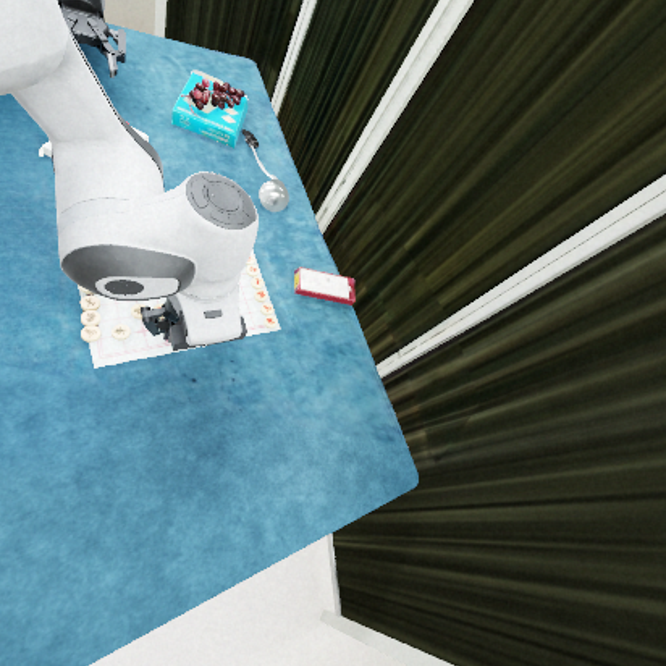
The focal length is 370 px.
Q1. From the camera, how far is the silver ladle seen at <272, 201>? Answer in mm.
A1. The estimated depth of the silver ladle seen at <272, 201> from the camera is 831 millimeters.

Q2. What depth does the camera see the red box seen at <316, 280> at? Answer in mm.
A2. The estimated depth of the red box seen at <316, 280> from the camera is 798 millimeters.

Q3. What's the 3D distance the surface at <466, 134> to the blue box seen at <225, 128>? Answer in mm.
A3. Taking depth into account, the surface at <466, 134> and the blue box seen at <225, 128> are 556 millimeters apart.

Q4. I'd like the distance from the camera to the blue box seen at <225, 128>. Answer in mm.
A4. Relative to the camera, the blue box seen at <225, 128> sits at a depth of 850 millimeters.

